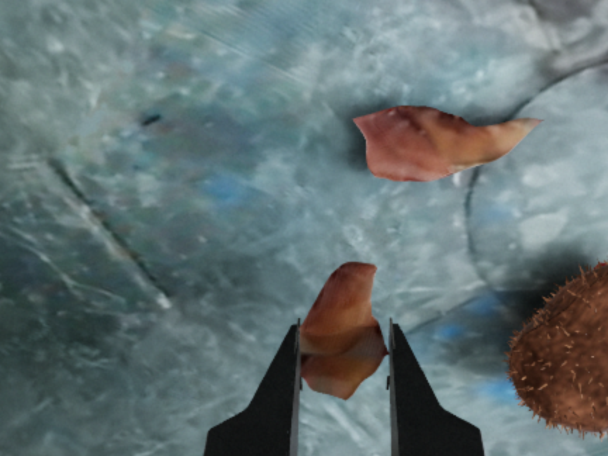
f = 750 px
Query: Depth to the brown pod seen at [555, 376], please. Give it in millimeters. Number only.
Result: 150
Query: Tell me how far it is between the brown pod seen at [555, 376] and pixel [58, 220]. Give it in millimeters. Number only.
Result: 111
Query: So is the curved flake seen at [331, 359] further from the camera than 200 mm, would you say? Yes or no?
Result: no
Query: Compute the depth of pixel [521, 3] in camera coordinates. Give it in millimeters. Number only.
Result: 141
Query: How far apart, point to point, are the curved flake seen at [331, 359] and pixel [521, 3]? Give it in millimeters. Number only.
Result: 78
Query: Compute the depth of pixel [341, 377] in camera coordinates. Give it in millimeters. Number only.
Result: 146
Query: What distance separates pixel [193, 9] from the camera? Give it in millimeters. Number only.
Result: 144
